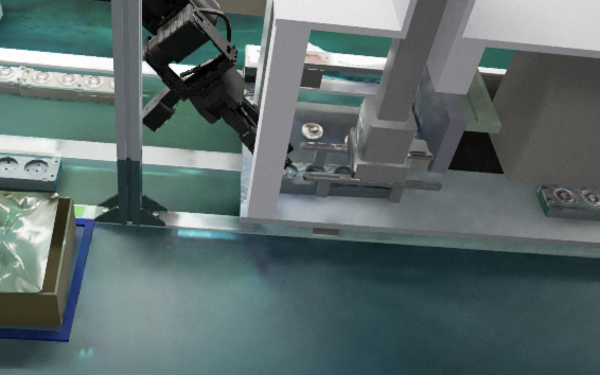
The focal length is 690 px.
Input: Not the pixel distance, the real one: how far is the long metal block located at x=48, y=88 from pixel x=147, y=57? Give it in centimetres. Roughly is fine.
Output: ~37 centimetres
Input: depth from camera for the long metal block located at x=48, y=88
Give it in centimetres. Roughly is fine.
Output: ~120 centimetres
Input: Tell me the distance between the camera and pixel x=0, y=76. Give it in centimetres. Roughly is fine.
Output: ~120 centimetres
Input: Need depth of pixel x=99, y=91 from the camera. Give it in centimetres. Roughly is fine.
Output: ~122 centimetres
